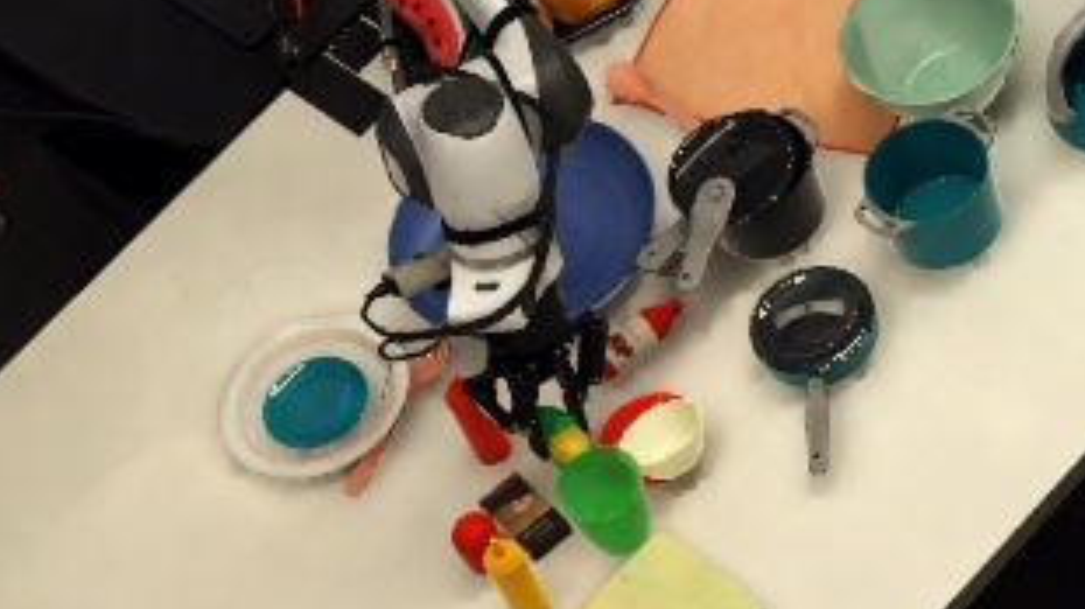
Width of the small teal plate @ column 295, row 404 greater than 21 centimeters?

No.

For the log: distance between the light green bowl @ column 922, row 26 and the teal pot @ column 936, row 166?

The 3D distance between the light green bowl @ column 922, row 26 and the teal pot @ column 936, row 166 comes to 15 centimeters.

